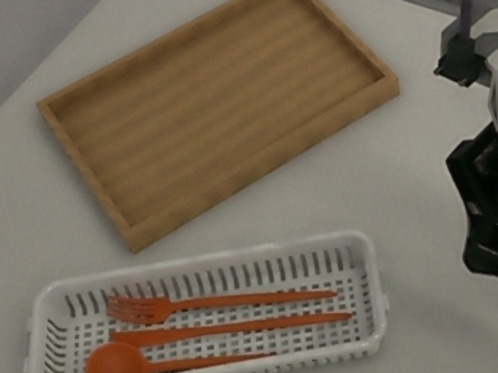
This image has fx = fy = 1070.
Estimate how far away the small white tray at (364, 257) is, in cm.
81.8
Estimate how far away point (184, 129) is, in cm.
98.0
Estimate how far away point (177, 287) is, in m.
0.880
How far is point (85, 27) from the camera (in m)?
1.087
